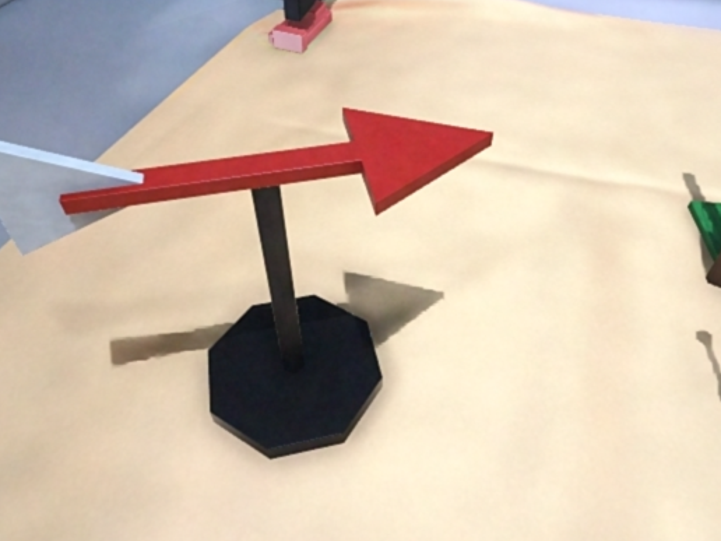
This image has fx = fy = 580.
Check if pixel (357, 193) is closer to camera than the weather vane at (270, 378). True or false?

False.

Can you tell how far pixel (192, 337) is from the camera? Measure in cm. Round it.

24 cm.

How far does pixel (639, 132) lie from the point of view of this shot? Measure in cm. Round it.

34 cm.

I'd like the distance from the camera to pixel (215, 362). Measure in cm. Round it.

23 cm.

I want the one farther from the camera, pixel (426, 270) or pixel (60, 7).

Pixel (60, 7).

What is the distance between the camera and pixel (387, 250)? Measure in cm. Round it.

27 cm.

